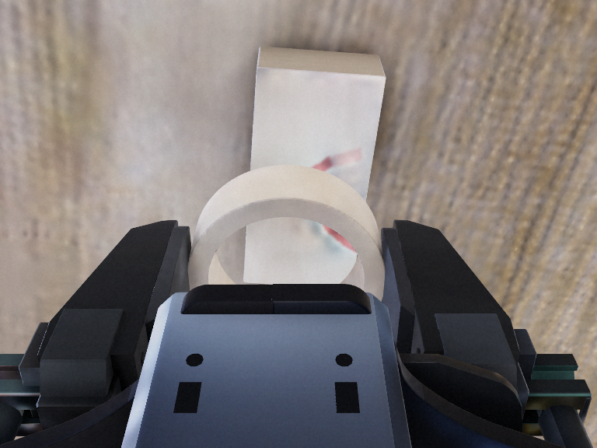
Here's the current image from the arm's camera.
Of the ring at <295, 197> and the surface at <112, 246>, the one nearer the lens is the ring at <295, 197>.
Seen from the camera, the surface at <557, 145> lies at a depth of 7 inches.
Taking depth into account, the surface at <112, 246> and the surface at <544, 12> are 5 inches apart.
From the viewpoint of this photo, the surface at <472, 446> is 4 inches away.
